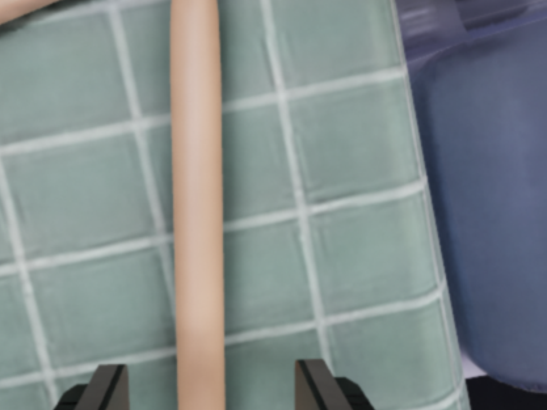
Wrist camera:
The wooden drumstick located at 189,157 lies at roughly one hundred seventy-seven millimetres from the camera.
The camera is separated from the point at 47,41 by one hundred eighty-four millimetres.
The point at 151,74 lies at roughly one hundred eighty-eight millimetres from the camera.
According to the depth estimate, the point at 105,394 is one hundred twenty-five millimetres from the camera.
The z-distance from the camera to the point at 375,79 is one hundred ninety-seven millimetres.
